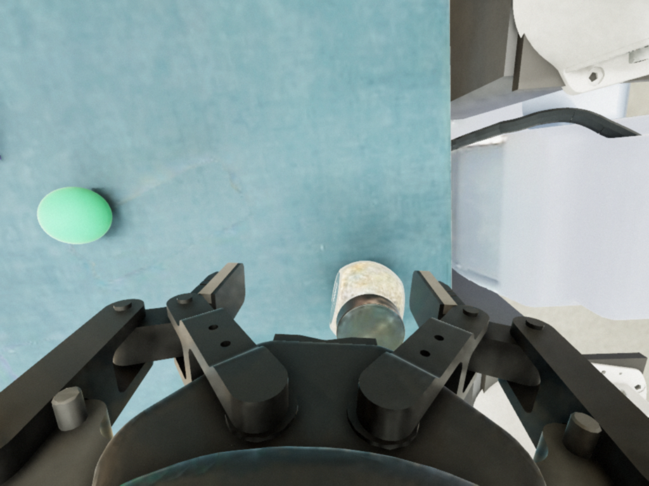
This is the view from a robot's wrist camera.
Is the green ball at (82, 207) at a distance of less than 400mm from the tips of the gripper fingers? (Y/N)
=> Y
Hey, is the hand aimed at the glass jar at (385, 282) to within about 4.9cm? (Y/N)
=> N
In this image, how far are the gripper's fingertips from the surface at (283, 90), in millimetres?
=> Close to 245mm.
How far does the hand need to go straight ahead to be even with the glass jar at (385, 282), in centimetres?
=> Around 13.2cm to go.
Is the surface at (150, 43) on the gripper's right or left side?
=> Looks like left.
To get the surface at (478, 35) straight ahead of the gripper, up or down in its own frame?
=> The gripper should go up.
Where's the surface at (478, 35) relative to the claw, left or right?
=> Right for the surface at (478, 35).
